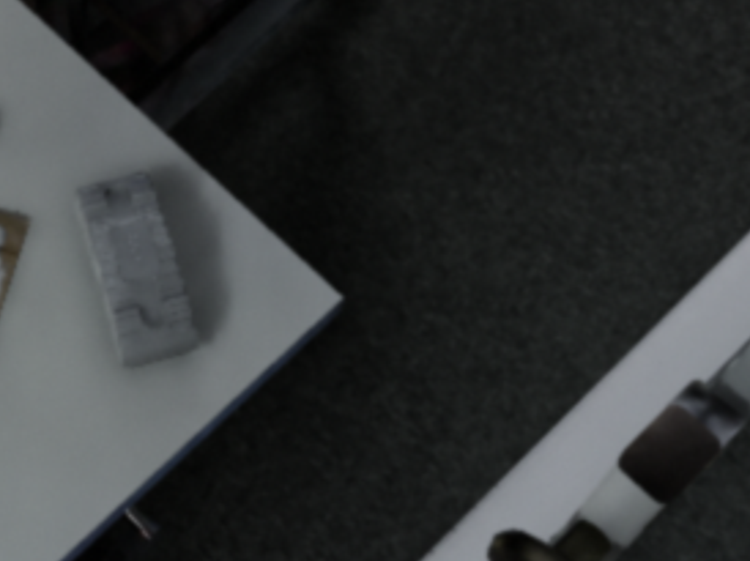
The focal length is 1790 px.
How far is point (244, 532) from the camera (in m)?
2.025
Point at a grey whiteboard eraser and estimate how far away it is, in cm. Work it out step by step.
Pixel: (113, 228)
Edge pixels: (110, 180), (163, 357)
Size in pixels = √((163 - 110)² + (357 - 180)²) = 185 px
True size ≈ 13.8 cm
Depth = focal length × true size / size in pixels = 1790 × 13.8 / 185 = 133.5 cm
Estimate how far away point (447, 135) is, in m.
2.184
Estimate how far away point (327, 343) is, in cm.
209.7
